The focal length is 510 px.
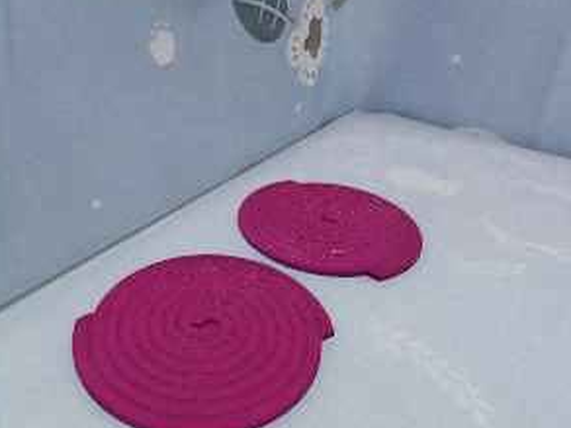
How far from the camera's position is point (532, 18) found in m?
0.494

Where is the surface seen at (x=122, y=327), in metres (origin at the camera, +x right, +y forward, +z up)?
(-0.083, 0.255, -0.056)

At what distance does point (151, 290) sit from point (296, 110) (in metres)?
0.248

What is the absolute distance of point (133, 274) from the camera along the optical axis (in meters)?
0.291

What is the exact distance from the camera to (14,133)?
22.6 centimetres

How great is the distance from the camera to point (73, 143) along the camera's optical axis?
0.258 m

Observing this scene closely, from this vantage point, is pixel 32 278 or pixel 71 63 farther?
pixel 32 278

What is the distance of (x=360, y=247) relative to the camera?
34.1cm

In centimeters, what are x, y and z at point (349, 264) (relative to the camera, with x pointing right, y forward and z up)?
(3.7, 32.3, -3.0)

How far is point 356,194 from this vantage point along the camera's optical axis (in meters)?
0.404

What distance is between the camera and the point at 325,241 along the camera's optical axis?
1.121ft

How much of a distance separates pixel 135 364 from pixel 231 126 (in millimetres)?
204

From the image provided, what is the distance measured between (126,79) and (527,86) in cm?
40.9

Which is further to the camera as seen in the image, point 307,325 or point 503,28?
point 503,28

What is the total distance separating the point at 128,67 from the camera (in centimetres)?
27.3

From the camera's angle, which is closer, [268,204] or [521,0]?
[268,204]

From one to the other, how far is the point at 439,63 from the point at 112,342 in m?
0.441

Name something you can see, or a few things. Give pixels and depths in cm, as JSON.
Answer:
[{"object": "magenta spiral disc", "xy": [266, 344], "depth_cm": 25.6}]
